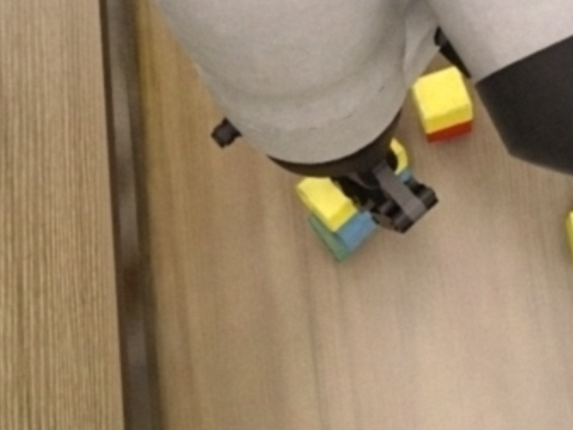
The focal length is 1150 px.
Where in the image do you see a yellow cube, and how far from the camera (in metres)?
(437, 113), 0.708 metres

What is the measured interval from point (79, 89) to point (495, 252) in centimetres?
28.1

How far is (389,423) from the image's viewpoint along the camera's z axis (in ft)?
2.377

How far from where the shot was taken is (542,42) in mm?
357

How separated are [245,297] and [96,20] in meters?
0.205

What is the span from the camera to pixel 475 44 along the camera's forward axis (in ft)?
1.252

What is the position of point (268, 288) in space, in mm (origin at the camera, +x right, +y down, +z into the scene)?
(-12, 49, 759)

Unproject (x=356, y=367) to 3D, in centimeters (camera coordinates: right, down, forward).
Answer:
(4.5, 9.8, 73.7)

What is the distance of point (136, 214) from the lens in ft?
2.580

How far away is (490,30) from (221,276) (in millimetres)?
421

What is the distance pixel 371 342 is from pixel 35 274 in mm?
221

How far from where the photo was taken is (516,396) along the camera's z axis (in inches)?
28.17

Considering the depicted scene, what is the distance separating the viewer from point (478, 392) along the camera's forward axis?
0.720m

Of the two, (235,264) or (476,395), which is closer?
(476,395)

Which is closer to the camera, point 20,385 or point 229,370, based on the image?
point 20,385

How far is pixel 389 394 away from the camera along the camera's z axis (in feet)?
2.392

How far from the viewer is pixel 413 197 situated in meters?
0.566
